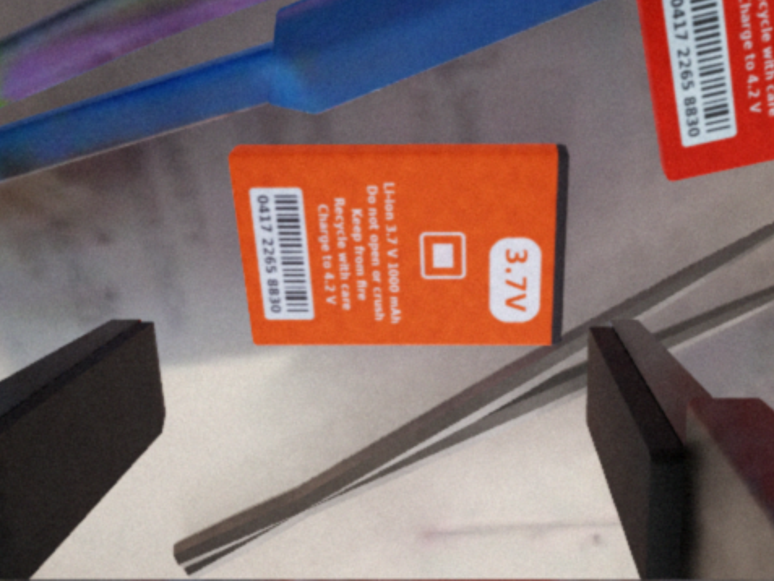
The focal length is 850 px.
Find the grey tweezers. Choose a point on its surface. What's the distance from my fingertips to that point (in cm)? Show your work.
Where the fingertips would meet: at (375, 374), depth ≈ 11.9 cm
Grey tweezers: at (511, 396), depth ≈ 14.7 cm
Ahead = object depth - fingertip depth = 14.7 - 11.9 = 2.8 cm
Right of the fingertips ≈ 2.0 cm
Down from the fingertips ≈ 0.8 cm
Distance = √(ahead² + right² + down²) = √(2.8² + 2.0² + 0.8²) = 3.5 cm
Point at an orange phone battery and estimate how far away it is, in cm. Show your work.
Position in the image: (434, 219)
Edge pixels: (240, 245), (565, 245)
Apparent span = 565 - 240 = 325 px
Actual span ≈ 5.1 cm
Depth = focal length × actual span / apparent span = 850 × 5.1 / 325 = 13.3 cm
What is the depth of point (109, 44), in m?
0.12
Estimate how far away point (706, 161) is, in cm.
12.8
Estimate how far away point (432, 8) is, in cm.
11.4
